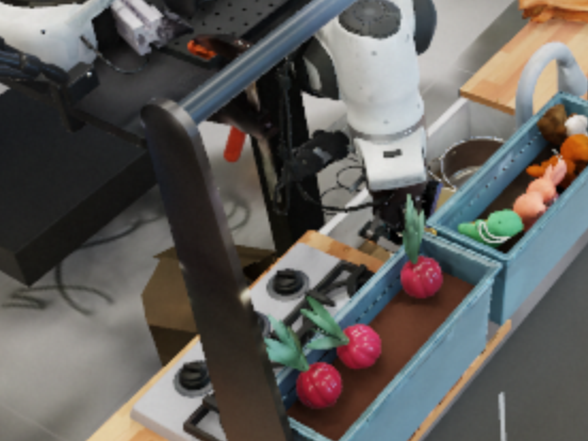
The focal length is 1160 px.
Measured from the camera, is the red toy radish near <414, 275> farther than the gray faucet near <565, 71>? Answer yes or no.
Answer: No.
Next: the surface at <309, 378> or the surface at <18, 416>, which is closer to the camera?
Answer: The surface at <309, 378>.
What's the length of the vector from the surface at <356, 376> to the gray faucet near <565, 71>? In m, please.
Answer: 0.47 metres.
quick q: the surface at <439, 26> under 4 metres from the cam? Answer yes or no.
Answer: Yes.
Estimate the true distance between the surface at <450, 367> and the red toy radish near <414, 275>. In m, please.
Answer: 0.10 metres.
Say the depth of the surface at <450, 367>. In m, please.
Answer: 1.13 metres.
